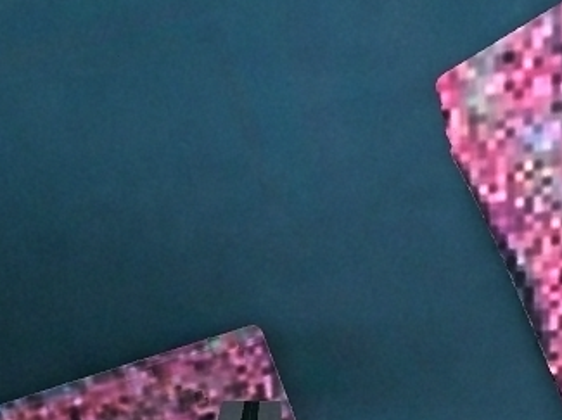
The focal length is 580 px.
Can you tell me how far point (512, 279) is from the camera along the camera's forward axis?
158 mm

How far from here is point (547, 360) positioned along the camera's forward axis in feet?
0.53

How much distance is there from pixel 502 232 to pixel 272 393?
0.260 ft

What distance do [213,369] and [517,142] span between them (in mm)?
104

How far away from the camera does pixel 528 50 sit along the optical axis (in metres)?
0.15

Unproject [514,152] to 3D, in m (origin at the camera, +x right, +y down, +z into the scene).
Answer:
(0.061, -0.015, 0.151)

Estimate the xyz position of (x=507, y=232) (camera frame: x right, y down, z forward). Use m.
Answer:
(0.061, 0.006, 0.154)

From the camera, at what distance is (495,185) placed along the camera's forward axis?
15.2 cm

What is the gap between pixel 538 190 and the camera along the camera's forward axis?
152 mm

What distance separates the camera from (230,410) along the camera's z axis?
0.12m

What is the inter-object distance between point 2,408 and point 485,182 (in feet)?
0.50

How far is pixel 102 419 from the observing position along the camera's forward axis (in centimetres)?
17.0

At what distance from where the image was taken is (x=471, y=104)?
149 millimetres

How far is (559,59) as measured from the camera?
14.6 cm

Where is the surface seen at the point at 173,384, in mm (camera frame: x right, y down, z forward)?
(-31, 51, 167)
